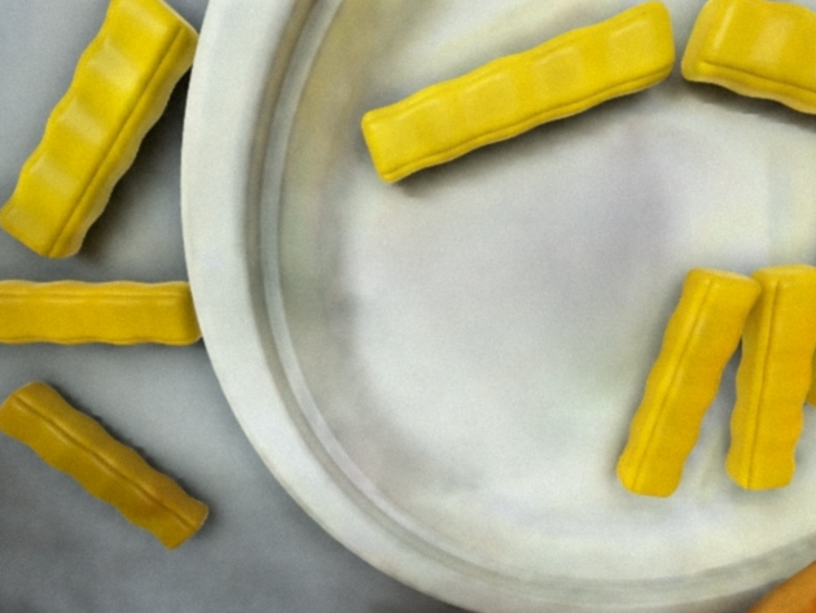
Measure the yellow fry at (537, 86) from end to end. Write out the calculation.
Real size ≈ 5.2 cm
Endpoints: (369, 150), (672, 35)
Apparent size = √((672 - 369)² + (150 - 35)²) = 324 px
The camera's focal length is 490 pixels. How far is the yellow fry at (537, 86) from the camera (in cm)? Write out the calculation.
Distance from the camera = focal length × real size / apparent size = 490 × 5.2 / 324 = 7.9 cm
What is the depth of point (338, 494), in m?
0.107
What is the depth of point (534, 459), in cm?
12.4
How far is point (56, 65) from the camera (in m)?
0.092
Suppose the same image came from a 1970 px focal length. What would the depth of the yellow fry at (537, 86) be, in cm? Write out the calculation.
Distance from the camera = focal length × real size / apparent size = 1970 × 5.2 / 324 = 31.6 cm
